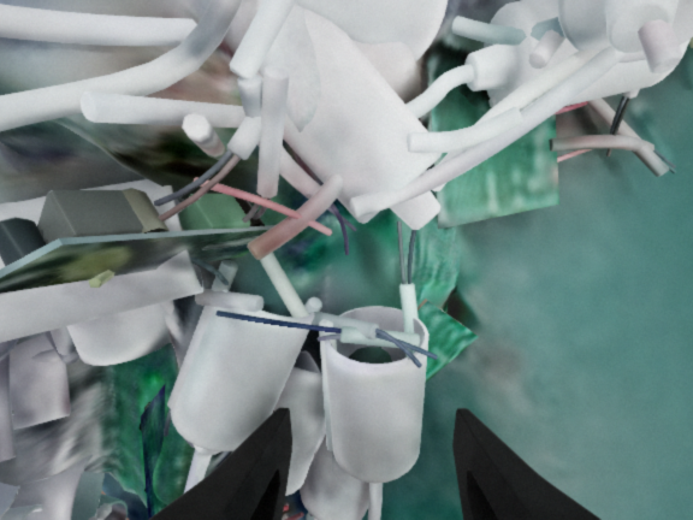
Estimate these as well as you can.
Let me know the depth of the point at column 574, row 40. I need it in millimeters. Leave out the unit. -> 71
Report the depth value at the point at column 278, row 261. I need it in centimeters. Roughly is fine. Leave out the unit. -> 10
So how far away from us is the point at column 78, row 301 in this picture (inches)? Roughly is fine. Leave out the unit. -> 3
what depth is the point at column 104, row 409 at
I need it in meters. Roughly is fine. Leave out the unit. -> 0.13
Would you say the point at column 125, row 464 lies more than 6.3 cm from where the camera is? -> Yep
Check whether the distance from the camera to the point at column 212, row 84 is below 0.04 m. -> Nope
